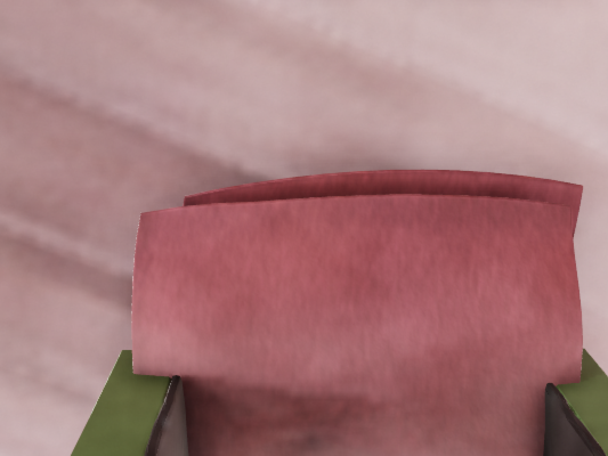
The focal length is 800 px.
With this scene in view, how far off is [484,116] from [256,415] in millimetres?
53

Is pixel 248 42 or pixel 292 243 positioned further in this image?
pixel 248 42

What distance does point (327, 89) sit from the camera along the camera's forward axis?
112mm

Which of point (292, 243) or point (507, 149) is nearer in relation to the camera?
point (292, 243)

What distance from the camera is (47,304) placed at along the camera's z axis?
0.125 meters

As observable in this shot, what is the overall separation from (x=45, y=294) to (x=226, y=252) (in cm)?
4.7

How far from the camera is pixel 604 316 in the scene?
0.128 m

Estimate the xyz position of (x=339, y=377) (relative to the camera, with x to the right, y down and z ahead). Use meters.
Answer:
(0.004, 0.017, 0.089)

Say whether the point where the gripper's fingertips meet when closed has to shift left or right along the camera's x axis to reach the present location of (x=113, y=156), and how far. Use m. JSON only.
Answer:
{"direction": "left", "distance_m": 0.034}

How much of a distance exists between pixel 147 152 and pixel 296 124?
22 mm

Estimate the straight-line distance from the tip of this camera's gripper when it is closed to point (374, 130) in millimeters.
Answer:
41

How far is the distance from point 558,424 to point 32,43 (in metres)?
0.083

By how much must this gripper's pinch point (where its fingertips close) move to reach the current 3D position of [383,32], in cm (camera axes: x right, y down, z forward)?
(0.5, -5.3, 0.4)

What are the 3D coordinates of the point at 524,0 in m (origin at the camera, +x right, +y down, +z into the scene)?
(0.029, -0.030, 0.107)

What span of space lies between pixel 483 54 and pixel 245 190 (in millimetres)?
40

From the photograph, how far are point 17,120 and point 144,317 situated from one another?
40 millimetres

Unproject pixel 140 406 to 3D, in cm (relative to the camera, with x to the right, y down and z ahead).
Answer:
(-1.7, 1.9, 8.6)

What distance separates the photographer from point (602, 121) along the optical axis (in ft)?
0.376

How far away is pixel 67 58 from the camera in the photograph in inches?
4.35

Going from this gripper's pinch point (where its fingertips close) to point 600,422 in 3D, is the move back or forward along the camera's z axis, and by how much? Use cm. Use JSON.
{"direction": "back", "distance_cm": 2.3}

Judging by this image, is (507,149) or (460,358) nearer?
(460,358)

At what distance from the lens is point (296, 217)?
3.51 inches

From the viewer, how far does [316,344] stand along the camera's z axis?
0.090 metres

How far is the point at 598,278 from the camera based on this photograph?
0.124 m

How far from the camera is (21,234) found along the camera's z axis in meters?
0.122
